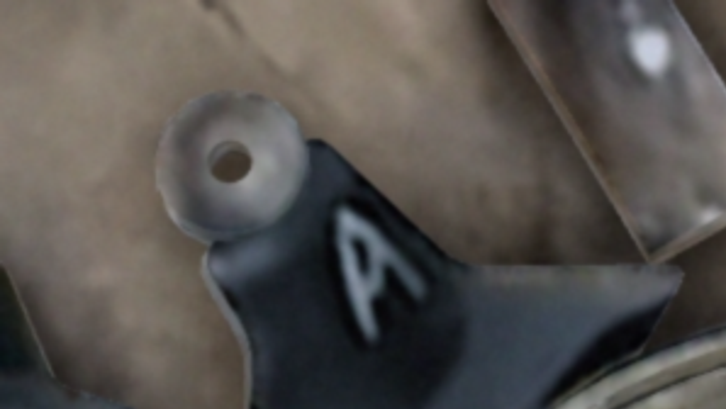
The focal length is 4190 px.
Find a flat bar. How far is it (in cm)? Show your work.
Location: (663, 110)
Endpoints: (572, 136), (706, 54)
Size in the image = sqrt((706 - 572)^2 + (136 - 54)^2) = 157 px
True size ≈ 1.9 cm
Distance = focal length * true size / size in the image = 4190 * 1.9 / 157 = 50.7 cm
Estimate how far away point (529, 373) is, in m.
0.488
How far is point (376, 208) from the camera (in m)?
0.486
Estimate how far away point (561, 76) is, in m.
0.506
